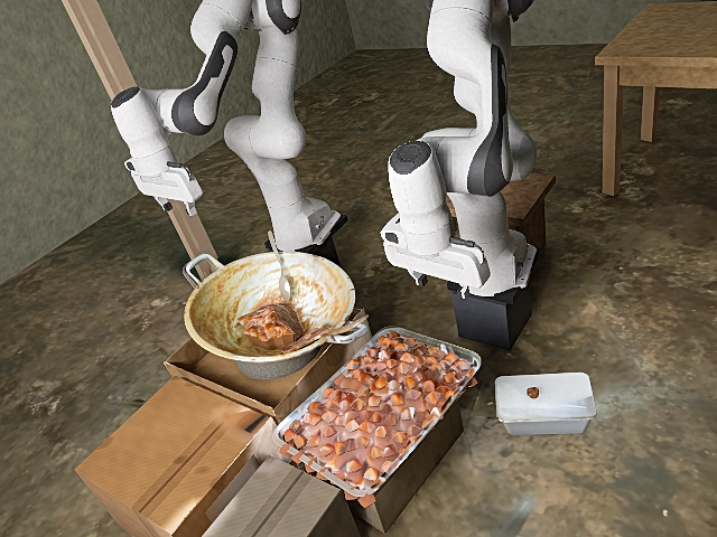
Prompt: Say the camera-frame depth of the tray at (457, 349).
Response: Around 1.18m.

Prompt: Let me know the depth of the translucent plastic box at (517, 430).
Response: Around 1.27m.

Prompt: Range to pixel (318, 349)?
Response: Around 1.41m.

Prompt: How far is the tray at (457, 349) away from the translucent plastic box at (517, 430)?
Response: Around 0.25m.

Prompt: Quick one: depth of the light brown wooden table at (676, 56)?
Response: Around 1.56m.

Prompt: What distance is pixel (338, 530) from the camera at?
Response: Around 1.07m.

